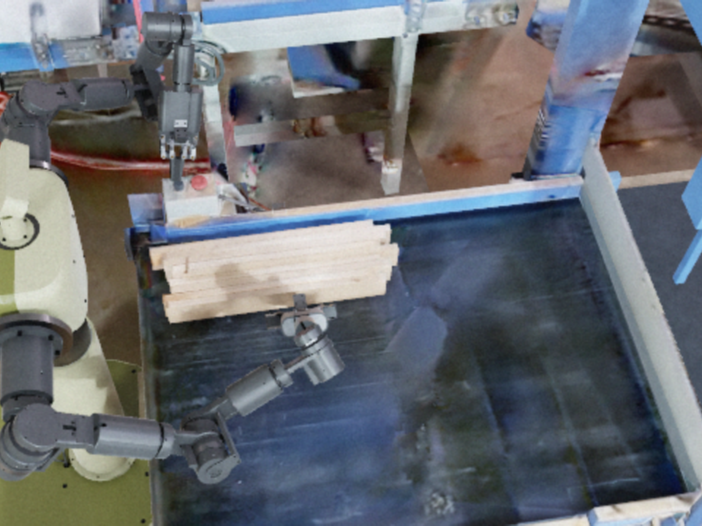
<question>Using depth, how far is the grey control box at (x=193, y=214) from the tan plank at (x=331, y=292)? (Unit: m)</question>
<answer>0.39 metres</answer>
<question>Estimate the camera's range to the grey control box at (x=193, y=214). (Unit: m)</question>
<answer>2.40 metres</answer>
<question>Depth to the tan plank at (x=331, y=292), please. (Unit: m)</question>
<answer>2.32 metres</answer>
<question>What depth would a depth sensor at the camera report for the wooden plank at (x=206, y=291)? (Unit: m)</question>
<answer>2.28 metres</answer>
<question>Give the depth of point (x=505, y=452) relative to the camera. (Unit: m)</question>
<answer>2.16 metres</answer>
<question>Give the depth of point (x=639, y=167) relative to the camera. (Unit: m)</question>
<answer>3.81 metres</answer>
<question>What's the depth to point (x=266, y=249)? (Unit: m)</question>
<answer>2.35 metres</answer>
